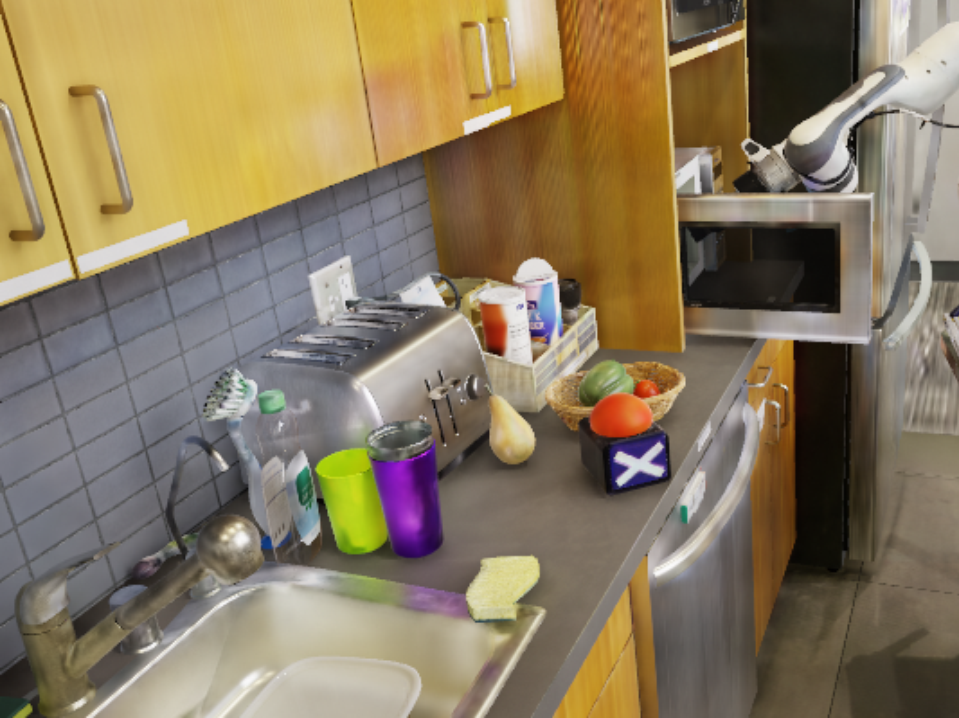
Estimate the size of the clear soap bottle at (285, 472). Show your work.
Real span ≈ 19.7 cm
Endpoints: (275, 414), (301, 566)
Apparent span = √((301 - 275)² + (566 - 414)²) = 154 px
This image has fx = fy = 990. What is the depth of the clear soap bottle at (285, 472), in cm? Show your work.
Distance = focal length × real span / apparent span = 990 × 19.7 / 154 = 126.6 cm
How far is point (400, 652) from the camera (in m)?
1.17
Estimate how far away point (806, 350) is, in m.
2.38
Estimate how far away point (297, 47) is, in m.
1.05
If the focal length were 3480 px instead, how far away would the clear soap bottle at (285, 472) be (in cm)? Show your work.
Distance = focal length × real span / apparent span = 3480 × 19.7 / 154 = 445.2 cm
